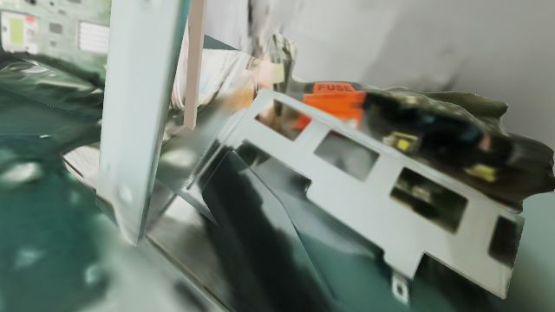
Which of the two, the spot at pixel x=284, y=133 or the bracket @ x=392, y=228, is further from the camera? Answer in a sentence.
Comparing the spot at pixel x=284, y=133 with the bracket @ x=392, y=228, the object at greater depth is the spot at pixel x=284, y=133.
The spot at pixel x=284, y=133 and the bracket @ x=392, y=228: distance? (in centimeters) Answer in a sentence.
Going straight from the spot at pixel x=284, y=133 to the bracket @ x=392, y=228 covers 12.3 cm.
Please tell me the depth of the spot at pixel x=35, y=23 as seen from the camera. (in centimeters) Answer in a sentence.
The picture puts the spot at pixel x=35, y=23 at a depth of 23.1 cm.
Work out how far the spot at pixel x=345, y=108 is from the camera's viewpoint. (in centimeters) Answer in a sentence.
The estimated depth of the spot at pixel x=345, y=108 from the camera is 22.5 cm.
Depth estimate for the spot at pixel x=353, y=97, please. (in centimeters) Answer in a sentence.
From where the picture was taken, the spot at pixel x=353, y=97 is about 23.1 cm away.
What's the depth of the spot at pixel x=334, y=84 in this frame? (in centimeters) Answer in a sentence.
The spot at pixel x=334, y=84 sits 26.0 cm from the camera.
